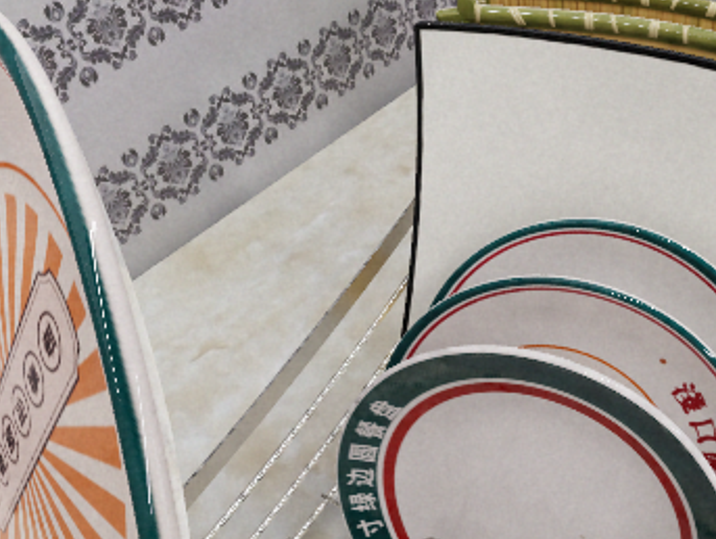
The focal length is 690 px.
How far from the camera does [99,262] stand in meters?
0.067

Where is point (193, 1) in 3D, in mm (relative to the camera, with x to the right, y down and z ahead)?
(-117, -201, 478)

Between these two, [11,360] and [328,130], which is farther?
[328,130]

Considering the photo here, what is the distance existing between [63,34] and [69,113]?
5.9 cm

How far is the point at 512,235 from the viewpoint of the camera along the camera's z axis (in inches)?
11.27

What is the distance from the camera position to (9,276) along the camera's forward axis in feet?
0.456

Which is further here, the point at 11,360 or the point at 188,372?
the point at 188,372

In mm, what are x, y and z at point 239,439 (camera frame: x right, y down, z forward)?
(-53, 78, 305)

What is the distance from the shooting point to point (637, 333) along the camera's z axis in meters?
0.240

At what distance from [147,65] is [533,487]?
392mm

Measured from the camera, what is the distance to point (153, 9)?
1.509ft

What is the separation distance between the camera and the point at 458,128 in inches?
12.15

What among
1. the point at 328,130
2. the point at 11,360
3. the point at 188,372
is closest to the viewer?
the point at 11,360

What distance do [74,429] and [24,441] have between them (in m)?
0.032

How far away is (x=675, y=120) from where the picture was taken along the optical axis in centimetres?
25.4

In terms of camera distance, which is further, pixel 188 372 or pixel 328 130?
pixel 328 130

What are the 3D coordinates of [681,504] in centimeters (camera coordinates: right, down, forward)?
(11.7, 7.9, 21.6)

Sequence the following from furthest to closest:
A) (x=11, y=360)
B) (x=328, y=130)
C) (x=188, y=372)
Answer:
1. (x=328, y=130)
2. (x=188, y=372)
3. (x=11, y=360)

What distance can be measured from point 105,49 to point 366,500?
0.350 m

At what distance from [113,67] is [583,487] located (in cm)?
40.7

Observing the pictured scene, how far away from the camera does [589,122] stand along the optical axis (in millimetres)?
277

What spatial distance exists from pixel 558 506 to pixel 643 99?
0.160m

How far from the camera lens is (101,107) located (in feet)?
1.534
